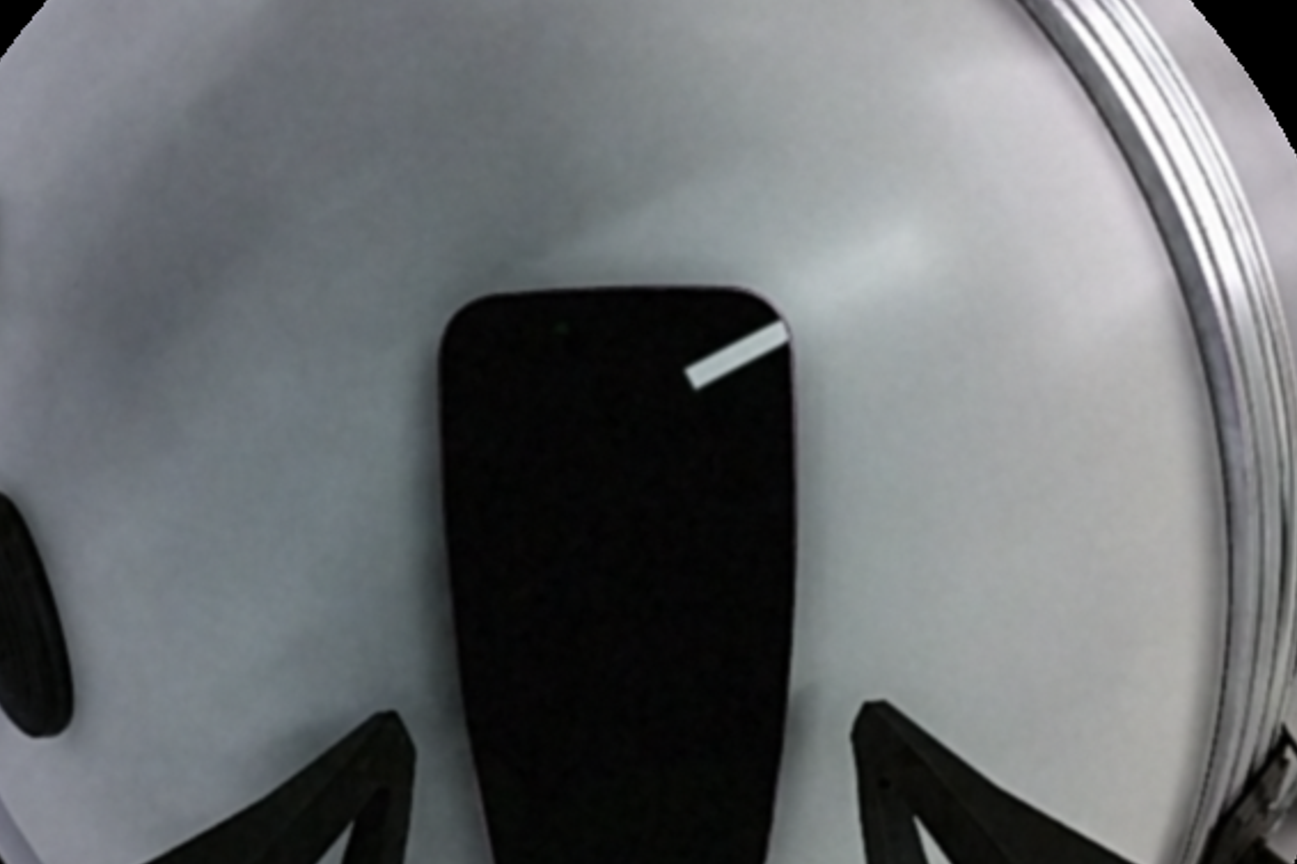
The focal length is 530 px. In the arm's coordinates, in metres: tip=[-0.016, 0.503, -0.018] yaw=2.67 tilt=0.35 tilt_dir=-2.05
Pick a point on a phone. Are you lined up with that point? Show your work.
Phone: at (557, 585)
Where the gripper would land: (628, 715)
Gap right in the image ~ -0.014 m
Gap up in the image ~ 0.029 m
Image right, in the arm's axes = (cos(yaw), sin(yaw)) = (cos(2.67), sin(2.67)) = (-0.891, 0.454)
Image up, in the arm's axes = (-sin(yaw), cos(yaw)) = (-0.454, -0.891)
Move = gap right * image right + gap up * image up = -0.014 * (-0.891, 0.454) + 0.029 * (-0.454, -0.891) = (-0.001, -0.032) m
New position = tip + move = (-0.016, 0.503) + (-0.001, -0.032) = (-0.017, 0.471) m
Distance to move = sqrt((-0.001)**2 + (-0.032)**2) = 0.032 m
Lined up (within 0.02 m)? 0.032 >= 0.02, so no
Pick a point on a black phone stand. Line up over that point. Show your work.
Black phone stand: at (42, 633)
Where the gripper would land: (628, 715)
Gap right in the image ~ -0.219 m
Gap up in the image ~ 0.000 m
Image right, in the arm's axes = (cos(yaw), sin(yaw)) = (cos(2.67), sin(2.67)) = (-0.891, 0.454)
Image up, in the arm's axes = (-sin(yaw), cos(yaw)) = (-0.454, -0.891)
Move = gap right * image right + gap up * image up = -0.219 * (-0.891, 0.454) + 0.000 * (-0.454, -0.891) = (0.195, -0.099) m
New position = tip + move = (-0.016, 0.503) + (0.195, -0.099) = (0.179, 0.404) m
Distance to move = sqrt(0.195**2 + (-0.099)**2) = 0.219 m
Already lined up (within 0.02 m)? 0.219 >= 0.02, so no
